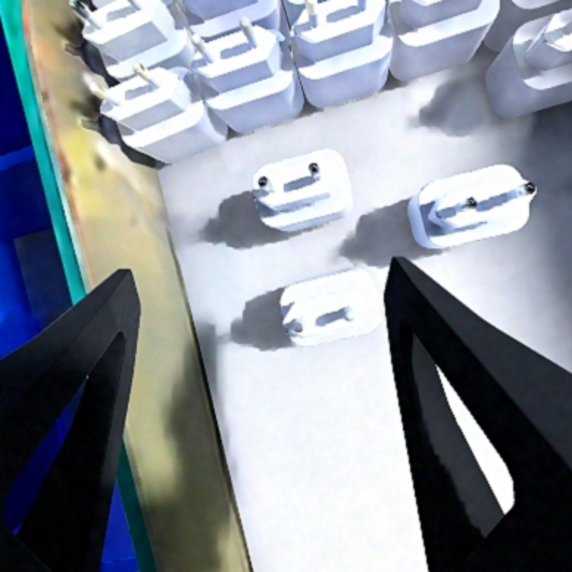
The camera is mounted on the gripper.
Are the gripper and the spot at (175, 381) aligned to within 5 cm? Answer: No.
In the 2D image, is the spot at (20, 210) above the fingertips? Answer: Yes.
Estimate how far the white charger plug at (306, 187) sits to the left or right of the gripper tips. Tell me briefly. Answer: 1.6 cm right, roughly.
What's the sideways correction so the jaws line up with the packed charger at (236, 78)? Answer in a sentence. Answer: It comes to 1.1 cm left.
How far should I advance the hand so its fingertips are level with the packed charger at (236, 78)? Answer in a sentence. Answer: It's 11.1 cm.
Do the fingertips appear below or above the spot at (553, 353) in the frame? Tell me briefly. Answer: In the frame, the fingertips are above the spot at (553, 353).
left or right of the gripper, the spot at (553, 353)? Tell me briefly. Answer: Easy: right.
